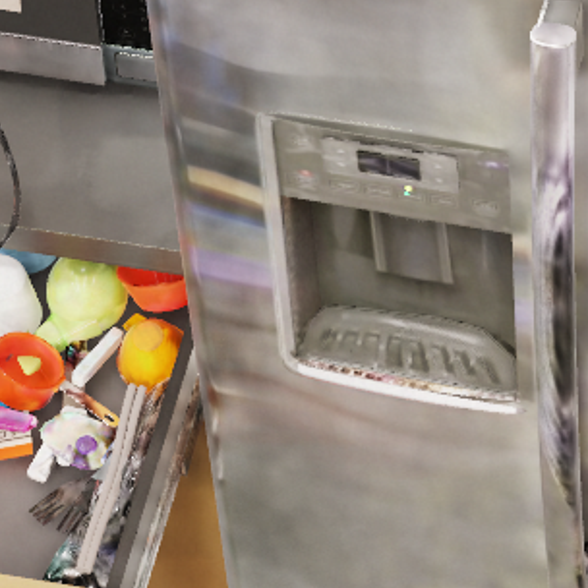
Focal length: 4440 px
Q1. At what distance from the camera does the iridescent flat disc at pixel column 62, row 430 appear? Report lengths in feet.
A1. 14.0 feet.

Q2. What depth would a depth sensor at the camera report for the red cup at pixel column 0, row 372? Report lengths in feet.
A2. 14.0 feet.

Q3. What's the range from the camera to pixel column 405, row 281? Report lengths in feet.
A3. 13.0 feet.

